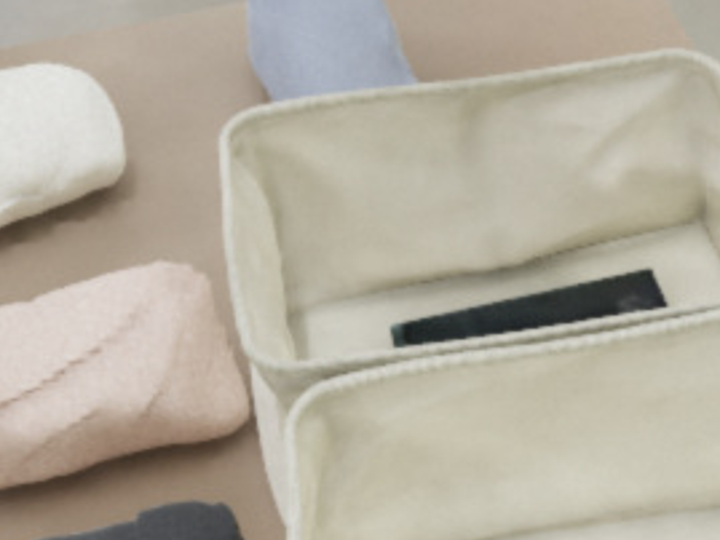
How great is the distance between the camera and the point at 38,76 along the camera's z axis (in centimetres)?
103.9

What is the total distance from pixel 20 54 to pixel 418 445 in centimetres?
66.5

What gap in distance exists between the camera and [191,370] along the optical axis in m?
0.837

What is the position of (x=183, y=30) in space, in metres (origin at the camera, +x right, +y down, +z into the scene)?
(-0.141, -0.191, 1.253)

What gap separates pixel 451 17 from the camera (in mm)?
1208

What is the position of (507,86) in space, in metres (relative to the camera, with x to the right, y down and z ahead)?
(0.082, -0.102, 0.877)

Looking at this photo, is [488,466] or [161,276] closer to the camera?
[488,466]

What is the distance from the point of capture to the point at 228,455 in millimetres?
861

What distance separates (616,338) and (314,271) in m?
0.277

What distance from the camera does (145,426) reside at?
842 millimetres

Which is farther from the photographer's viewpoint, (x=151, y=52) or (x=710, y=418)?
(x=151, y=52)

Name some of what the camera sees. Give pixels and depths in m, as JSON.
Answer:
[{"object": "blue folded towel", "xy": [314, 33], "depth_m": 1.080}, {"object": "pink rolled towel", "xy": [145, 380], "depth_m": 0.822}]

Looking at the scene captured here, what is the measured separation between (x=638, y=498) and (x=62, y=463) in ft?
1.009

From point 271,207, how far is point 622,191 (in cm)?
20.3

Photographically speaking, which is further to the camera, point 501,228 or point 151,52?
point 151,52

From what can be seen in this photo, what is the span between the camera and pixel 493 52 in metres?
1.159

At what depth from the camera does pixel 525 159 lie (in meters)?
0.898

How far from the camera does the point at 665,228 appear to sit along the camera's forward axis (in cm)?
94.9
